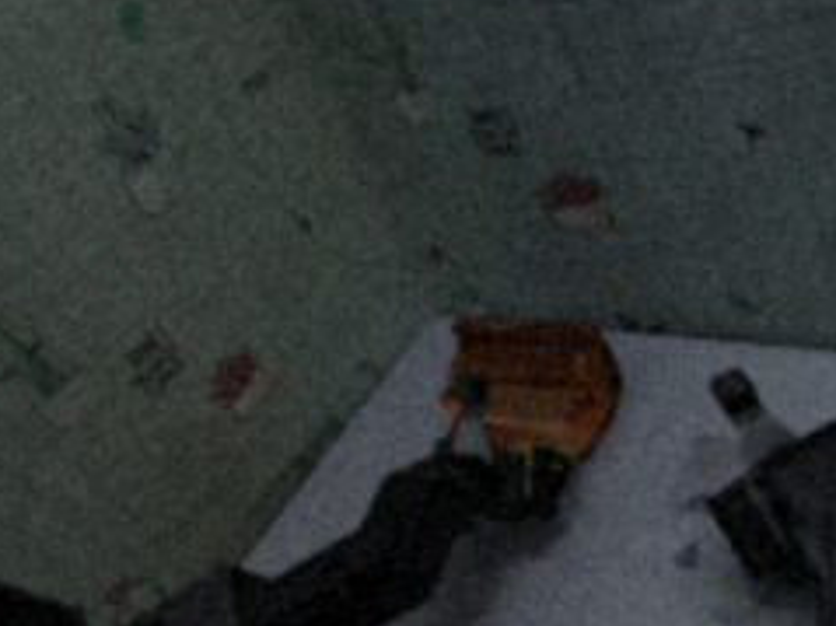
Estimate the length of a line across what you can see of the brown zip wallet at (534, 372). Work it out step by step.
Physical size ≈ 12.8 cm
Opposite edges: (532, 440), (537, 322)
Size in the image = √((537 - 532)² + (440 - 322)²) = 118 px
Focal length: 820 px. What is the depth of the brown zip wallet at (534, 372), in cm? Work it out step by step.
Distance = focal length × physical size / size in the image = 820 × 12.8 / 118 = 88.9 cm
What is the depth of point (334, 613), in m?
0.671
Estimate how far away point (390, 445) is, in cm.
103.2
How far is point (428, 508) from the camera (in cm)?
68.3
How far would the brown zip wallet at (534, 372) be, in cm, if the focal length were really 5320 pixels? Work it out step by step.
Distance = focal length × physical size / size in the image = 5320 × 12.8 / 118 = 577.1 cm
